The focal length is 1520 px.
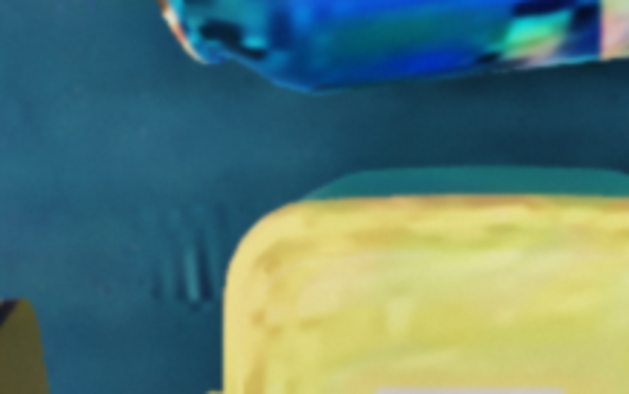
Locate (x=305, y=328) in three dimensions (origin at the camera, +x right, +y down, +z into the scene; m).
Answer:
(-0.001, 0.017, 0.198)

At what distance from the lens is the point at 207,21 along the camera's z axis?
0.211 m

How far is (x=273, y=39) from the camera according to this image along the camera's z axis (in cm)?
20.5

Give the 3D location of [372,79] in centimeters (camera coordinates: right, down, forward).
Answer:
(0.8, -1.7, 21.6)

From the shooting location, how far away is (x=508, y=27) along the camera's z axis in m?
0.202

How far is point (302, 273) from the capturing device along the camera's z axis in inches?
7.69

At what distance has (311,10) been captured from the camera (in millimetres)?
200

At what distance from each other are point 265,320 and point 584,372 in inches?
1.65

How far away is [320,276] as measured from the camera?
19.5 centimetres

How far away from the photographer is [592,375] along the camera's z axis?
195 millimetres

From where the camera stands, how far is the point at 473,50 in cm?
20.7

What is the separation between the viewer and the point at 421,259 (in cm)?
19.3

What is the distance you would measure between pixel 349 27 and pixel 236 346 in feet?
0.148

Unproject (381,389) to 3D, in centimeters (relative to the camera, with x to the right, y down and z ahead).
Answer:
(0.9, 2.5, 19.8)
